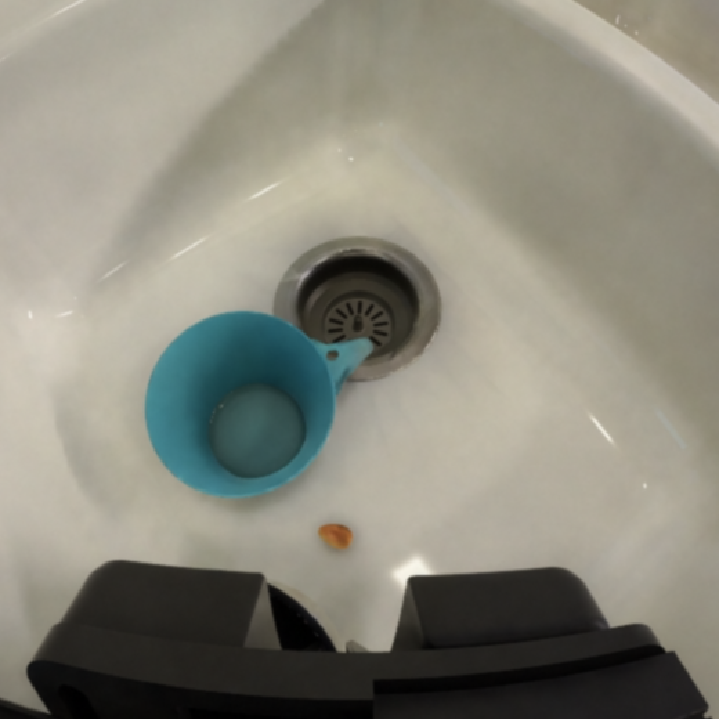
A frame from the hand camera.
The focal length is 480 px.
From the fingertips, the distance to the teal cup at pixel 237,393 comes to 7.2 inches.
